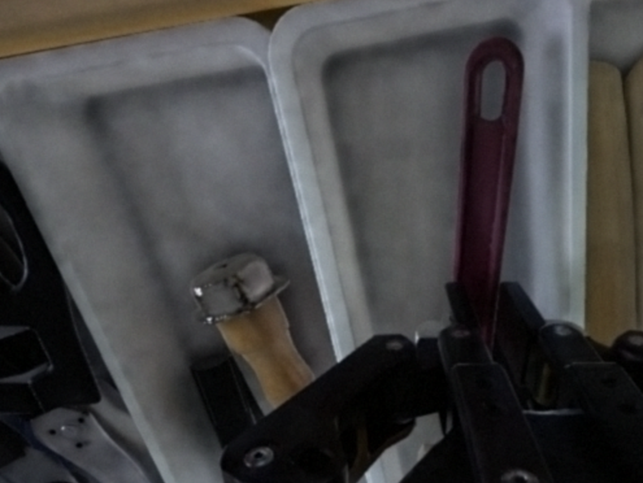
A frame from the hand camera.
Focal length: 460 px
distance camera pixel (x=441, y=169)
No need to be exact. 20 cm.
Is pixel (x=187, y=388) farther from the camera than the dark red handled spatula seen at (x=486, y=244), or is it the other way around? Pixel (x=187, y=388).
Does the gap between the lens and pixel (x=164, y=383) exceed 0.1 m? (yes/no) Yes.
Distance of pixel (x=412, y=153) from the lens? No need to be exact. 20 cm.
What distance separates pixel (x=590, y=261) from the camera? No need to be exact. 18 cm.
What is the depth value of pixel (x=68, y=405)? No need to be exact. 20 cm.
